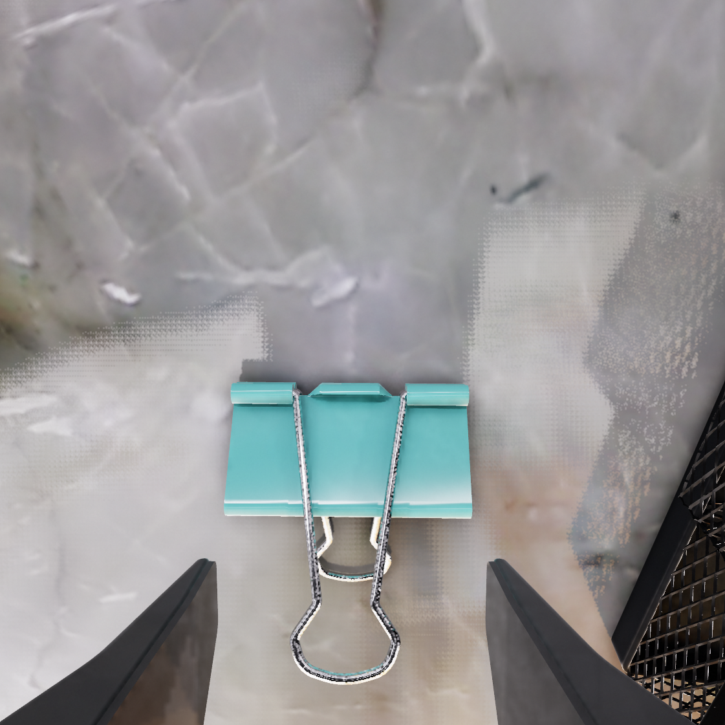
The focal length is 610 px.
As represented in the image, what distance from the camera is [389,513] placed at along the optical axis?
0.117m

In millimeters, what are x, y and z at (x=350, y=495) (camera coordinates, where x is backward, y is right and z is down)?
(-120, -2, 26)

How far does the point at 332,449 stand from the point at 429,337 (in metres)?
0.031

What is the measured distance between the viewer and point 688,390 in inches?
5.21

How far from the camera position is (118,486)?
0.145 metres

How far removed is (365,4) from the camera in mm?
103

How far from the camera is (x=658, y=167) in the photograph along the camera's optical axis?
0.113 m

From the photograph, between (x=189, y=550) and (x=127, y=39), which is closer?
(x=127, y=39)

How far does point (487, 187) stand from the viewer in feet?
0.378

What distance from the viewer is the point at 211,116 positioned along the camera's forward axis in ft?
0.363

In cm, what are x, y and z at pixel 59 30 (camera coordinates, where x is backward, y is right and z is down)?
(-10.5, -5.1, -5.6)

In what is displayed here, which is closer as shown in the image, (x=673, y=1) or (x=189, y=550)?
(x=673, y=1)

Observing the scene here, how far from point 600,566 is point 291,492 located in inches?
3.37

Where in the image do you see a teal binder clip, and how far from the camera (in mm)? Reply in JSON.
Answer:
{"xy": [356, 448], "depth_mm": 124}

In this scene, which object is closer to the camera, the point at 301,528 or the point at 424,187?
the point at 424,187

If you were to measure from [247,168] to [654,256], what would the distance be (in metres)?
0.080

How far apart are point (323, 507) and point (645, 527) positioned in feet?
0.272

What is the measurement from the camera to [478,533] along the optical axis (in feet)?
0.491
